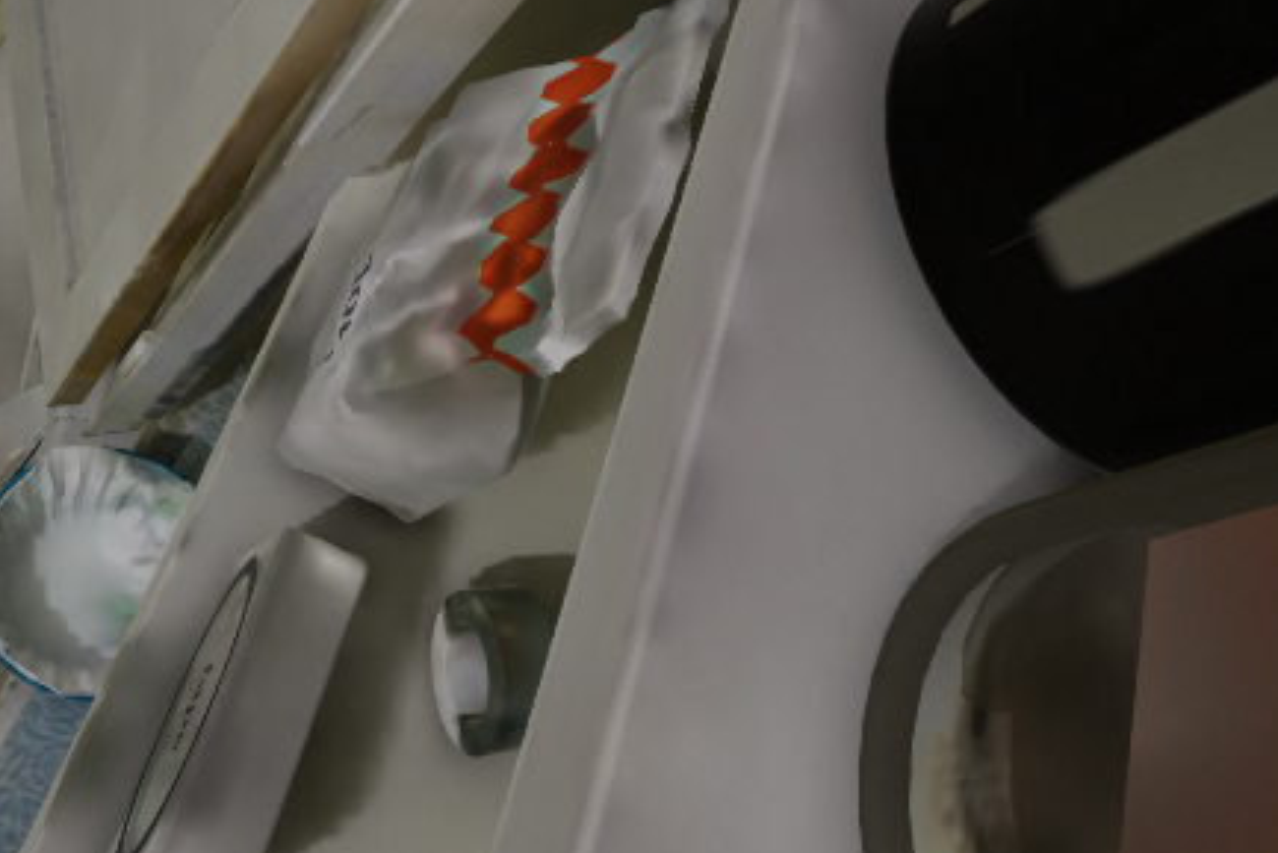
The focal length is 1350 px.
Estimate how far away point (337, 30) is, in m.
0.419
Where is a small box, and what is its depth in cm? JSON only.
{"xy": [258, 683], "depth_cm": 34.1}
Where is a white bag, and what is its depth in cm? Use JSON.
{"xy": [473, 361], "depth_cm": 33.5}
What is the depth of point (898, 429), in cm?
15.5
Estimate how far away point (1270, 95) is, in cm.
12.5
